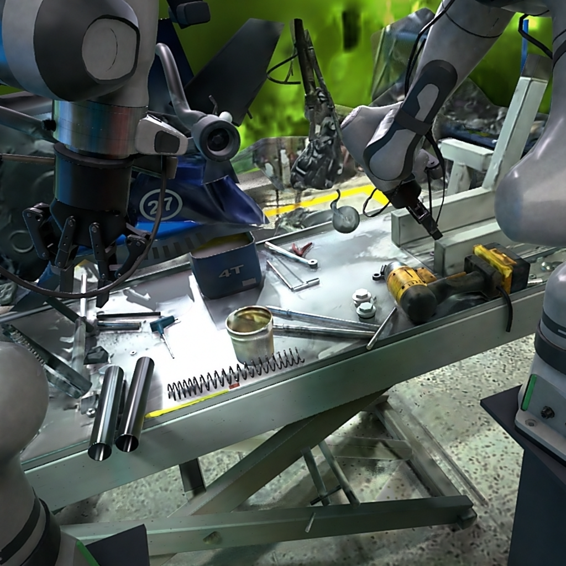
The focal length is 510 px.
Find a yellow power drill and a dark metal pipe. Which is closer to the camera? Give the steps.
Yellow power drill: pixel (495, 267), depth ≈ 105.9 cm
Dark metal pipe: pixel (109, 405), depth ≈ 88.1 cm
Depths: 88.1 < 105.9
Closer to the camera: dark metal pipe
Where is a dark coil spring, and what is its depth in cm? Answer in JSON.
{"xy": [245, 365], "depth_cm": 94.3}
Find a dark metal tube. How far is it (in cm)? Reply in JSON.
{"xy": [138, 404], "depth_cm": 87.2}
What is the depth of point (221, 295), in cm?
121.8
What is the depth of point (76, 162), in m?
0.489
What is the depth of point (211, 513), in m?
1.136
